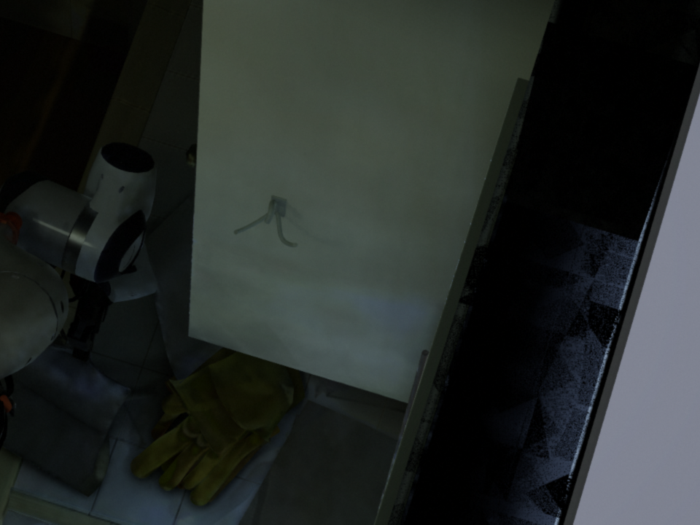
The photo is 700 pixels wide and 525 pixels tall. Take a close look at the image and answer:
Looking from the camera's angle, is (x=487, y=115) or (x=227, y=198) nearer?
(x=487, y=115)

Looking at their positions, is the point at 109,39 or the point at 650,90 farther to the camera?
the point at 109,39

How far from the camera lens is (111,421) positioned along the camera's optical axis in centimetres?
437.4

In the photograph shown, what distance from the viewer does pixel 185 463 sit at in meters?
4.344

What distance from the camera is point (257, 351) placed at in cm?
406.1

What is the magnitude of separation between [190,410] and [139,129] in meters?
0.441

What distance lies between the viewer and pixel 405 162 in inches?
136.11

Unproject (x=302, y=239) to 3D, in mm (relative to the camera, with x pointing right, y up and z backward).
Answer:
(-54, 26, -3715)

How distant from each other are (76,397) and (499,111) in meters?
1.239

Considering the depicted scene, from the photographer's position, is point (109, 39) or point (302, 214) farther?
point (109, 39)

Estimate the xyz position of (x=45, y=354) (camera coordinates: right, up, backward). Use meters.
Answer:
(-0.402, -0.122, -4.352)

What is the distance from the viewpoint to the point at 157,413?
4.412m

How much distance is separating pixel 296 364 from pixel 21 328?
424 millimetres

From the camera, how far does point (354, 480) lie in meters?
4.387

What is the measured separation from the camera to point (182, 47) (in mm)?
4633

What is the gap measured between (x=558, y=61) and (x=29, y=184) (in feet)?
4.248

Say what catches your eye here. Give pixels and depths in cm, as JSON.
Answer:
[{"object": "yellow gloves", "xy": [231, 405], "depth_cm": 435.8}]

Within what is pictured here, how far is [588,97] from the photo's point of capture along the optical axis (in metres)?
3.039
